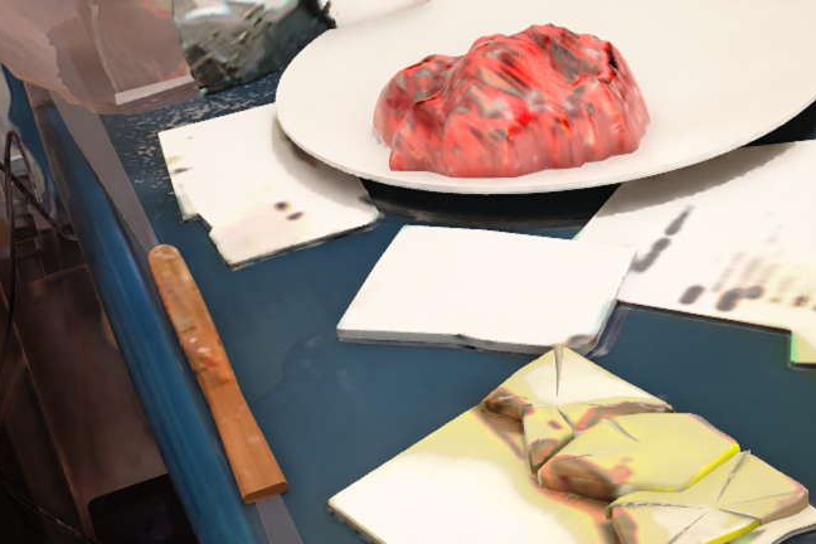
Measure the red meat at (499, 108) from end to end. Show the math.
Physical size ≈ 11.0 cm
Edge pixels: (380, 138), (634, 76)
Apparent size = √((634 − 380)² + (138 − 76)²) = 261 px
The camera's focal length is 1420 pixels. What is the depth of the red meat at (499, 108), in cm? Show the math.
Distance = focal length × physical size ÷ apparent size = 1420 × 11.0 ÷ 261 = 59.8 cm
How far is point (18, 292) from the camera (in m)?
1.31
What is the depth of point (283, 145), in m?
0.65
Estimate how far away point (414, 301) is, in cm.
50.9
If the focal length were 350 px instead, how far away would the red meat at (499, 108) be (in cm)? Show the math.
Distance = focal length × physical size ÷ apparent size = 350 × 11.0 ÷ 261 = 14.8 cm
